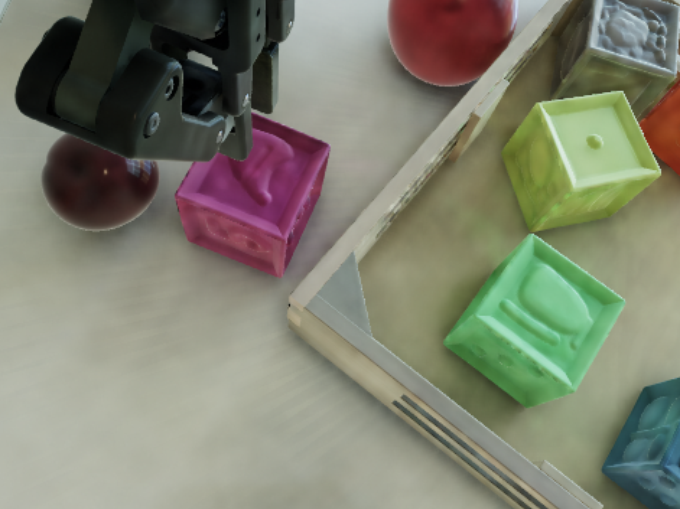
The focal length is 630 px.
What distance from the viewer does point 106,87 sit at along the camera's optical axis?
131 millimetres

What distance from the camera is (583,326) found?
0.28 m

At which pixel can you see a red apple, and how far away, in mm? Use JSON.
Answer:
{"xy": [471, 28], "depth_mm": 332}

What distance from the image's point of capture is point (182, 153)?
0.526 feet

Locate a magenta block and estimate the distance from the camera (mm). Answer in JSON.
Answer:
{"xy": [273, 179], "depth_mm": 299}

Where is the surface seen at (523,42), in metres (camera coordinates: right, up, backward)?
(0.102, 0.118, -0.341)

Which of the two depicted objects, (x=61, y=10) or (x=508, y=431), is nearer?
(x=508, y=431)

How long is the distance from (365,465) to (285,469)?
3.9cm

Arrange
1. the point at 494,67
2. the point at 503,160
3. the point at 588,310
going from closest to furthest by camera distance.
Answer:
the point at 588,310
the point at 494,67
the point at 503,160

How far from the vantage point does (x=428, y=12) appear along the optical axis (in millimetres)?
332

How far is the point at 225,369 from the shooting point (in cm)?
31.7

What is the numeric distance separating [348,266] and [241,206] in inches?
2.24

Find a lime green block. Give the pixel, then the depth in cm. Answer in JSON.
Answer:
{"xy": [594, 172], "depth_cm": 31.5}

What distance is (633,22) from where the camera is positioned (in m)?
0.35

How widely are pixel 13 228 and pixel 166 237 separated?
7.5cm

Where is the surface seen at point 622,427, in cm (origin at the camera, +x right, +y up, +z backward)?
(14.7, -9.0, -32.0)

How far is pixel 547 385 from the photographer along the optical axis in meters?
0.29

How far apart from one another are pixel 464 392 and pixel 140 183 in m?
0.19

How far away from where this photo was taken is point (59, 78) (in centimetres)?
13.1

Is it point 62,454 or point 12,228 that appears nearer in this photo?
point 62,454
